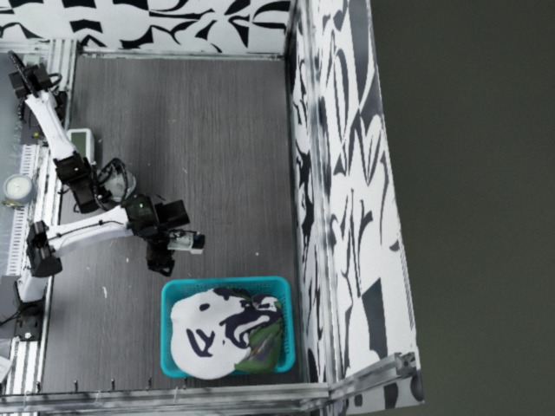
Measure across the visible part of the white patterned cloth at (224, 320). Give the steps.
Real size ≈ 24.6 cm
Edge pixels: (224, 287), (224, 375)
Apparent size = 375 − 287 = 88 px
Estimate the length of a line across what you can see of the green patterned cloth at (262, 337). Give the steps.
Real size ≈ 9.2 cm
Edge pixels: (251, 332), (280, 347)
Apparent size = √((280 − 251)² + (347 − 332)²) = 33 px
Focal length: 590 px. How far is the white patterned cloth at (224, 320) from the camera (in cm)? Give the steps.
Depth = focal length × real size / apparent size = 590 × 24.6 / 88 = 164.9 cm
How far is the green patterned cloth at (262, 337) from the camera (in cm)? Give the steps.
Depth = focal length × real size / apparent size = 590 × 9.2 / 33 = 164.5 cm
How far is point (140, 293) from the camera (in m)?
1.727
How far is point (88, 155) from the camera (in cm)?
181.5
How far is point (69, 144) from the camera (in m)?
1.532
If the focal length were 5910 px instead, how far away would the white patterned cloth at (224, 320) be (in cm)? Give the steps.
Depth = focal length × real size / apparent size = 5910 × 24.6 / 88 = 1652.1 cm
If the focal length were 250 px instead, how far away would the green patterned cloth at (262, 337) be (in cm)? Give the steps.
Depth = focal length × real size / apparent size = 250 × 9.2 / 33 = 69.7 cm
